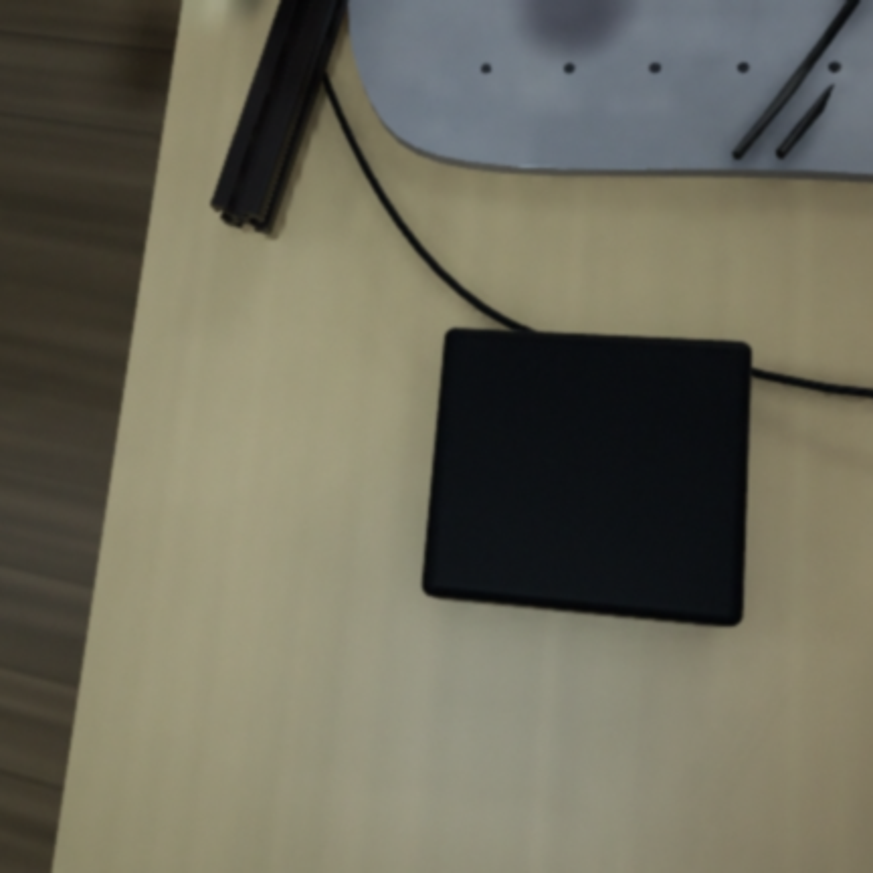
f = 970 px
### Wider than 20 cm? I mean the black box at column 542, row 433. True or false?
false

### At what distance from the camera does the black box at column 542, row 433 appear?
roughly 39.9 cm

